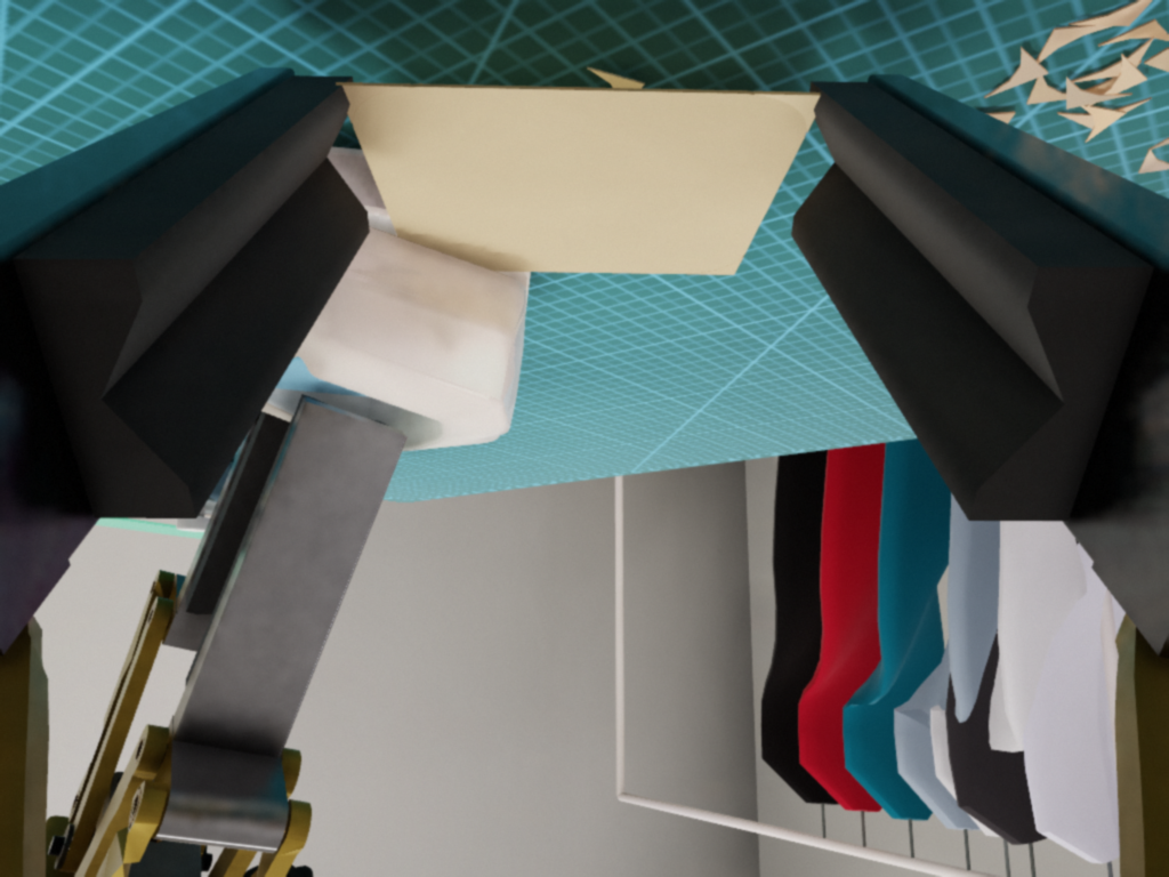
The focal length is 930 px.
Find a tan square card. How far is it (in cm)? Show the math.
Pixel: (514, 144)
Edges: (372, 175), (780, 184)
Apparent span = √((780 − 372)² + (184 − 175)²) = 408 px
Physical span ≈ 5.9 cm
Depth = focal length × physical span ÷ apparent span = 930 × 5.9 ÷ 408 = 13.4 cm
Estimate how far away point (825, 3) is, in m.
0.12
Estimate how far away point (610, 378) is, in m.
0.28
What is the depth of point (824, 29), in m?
0.12
